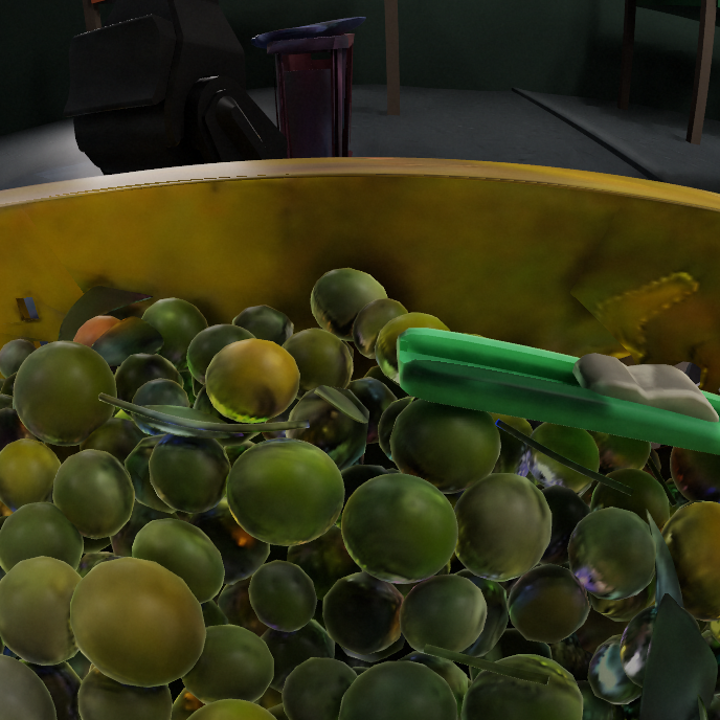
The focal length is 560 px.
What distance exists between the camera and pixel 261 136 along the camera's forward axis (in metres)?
0.256

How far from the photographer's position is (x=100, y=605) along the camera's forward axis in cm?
8.3

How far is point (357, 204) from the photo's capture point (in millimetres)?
156

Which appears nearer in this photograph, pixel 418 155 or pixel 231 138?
pixel 231 138

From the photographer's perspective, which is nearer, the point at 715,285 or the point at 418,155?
the point at 715,285

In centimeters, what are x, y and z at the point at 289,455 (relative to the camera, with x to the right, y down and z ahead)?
(-1.4, 1.9, 11.0)

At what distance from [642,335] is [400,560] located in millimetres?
117

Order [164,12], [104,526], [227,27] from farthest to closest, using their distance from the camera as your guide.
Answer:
[227,27], [164,12], [104,526]

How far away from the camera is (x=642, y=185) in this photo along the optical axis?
0.150 metres

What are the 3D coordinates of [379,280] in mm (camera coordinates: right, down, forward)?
(6, -24, 169)

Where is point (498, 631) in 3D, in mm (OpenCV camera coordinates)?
(31, 59, 111)

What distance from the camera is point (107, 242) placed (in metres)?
0.172

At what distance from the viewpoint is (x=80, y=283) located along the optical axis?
182 mm

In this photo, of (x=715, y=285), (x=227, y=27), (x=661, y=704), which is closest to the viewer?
(x=661, y=704)

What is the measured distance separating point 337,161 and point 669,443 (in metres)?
0.122

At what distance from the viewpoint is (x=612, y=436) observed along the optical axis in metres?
0.140

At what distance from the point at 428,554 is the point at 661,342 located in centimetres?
11.8

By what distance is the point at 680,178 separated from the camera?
135.6cm

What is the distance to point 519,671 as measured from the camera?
8.0 centimetres

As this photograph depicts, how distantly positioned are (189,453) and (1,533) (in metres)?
0.049

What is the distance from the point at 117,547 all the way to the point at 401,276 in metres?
0.110

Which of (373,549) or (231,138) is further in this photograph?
(231,138)
